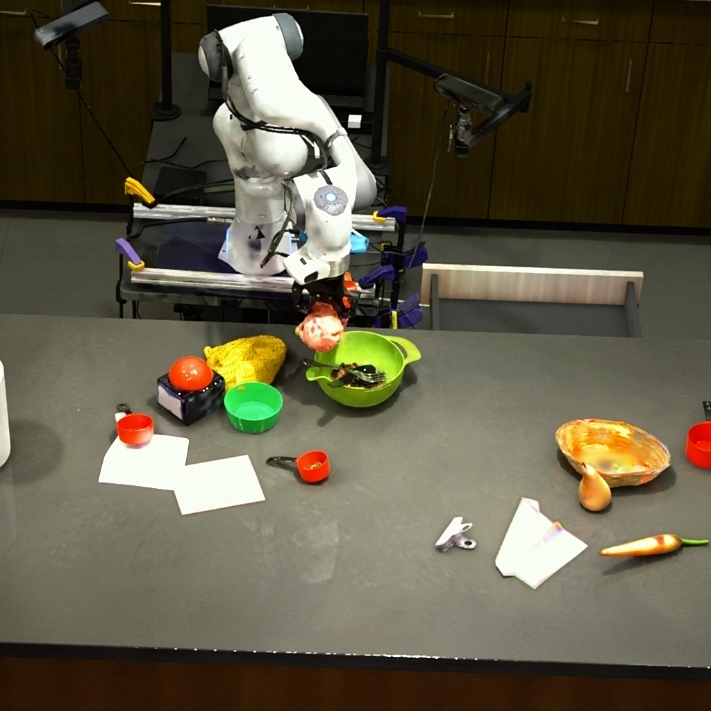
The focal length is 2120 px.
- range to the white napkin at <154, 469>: 425 centimeters
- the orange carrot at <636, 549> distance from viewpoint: 408 centimeters
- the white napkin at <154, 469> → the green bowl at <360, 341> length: 54 centimeters
